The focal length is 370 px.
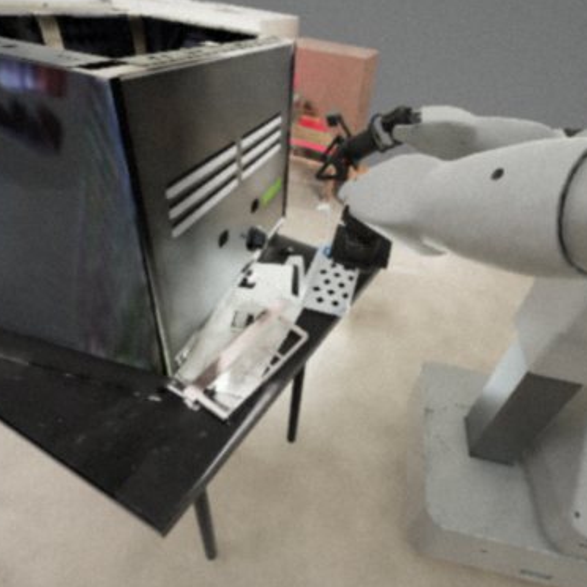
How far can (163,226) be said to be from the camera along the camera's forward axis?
44.0 cm

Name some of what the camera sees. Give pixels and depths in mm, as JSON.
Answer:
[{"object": "white perforated metal panel", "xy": [310, 294], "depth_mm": 689}]

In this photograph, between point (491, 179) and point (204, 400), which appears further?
point (204, 400)

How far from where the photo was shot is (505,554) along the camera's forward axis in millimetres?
865

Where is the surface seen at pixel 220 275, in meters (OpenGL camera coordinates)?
(-0.120, 0.033, -0.633)

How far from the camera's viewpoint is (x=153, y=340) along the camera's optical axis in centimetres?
50.6

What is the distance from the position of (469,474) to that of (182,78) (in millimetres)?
1055

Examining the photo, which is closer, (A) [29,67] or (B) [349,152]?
(A) [29,67]

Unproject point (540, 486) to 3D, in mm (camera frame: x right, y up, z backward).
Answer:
(609, -473, -874)

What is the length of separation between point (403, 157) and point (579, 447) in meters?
0.841

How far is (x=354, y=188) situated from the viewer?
47.2 cm

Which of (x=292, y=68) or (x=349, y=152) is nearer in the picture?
(x=292, y=68)

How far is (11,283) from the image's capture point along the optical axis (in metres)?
0.523

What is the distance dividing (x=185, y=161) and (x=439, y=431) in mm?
962

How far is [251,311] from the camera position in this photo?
655 mm

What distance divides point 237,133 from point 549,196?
454 mm

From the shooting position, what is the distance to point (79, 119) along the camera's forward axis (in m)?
0.334

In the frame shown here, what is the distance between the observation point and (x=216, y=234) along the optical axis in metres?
0.580
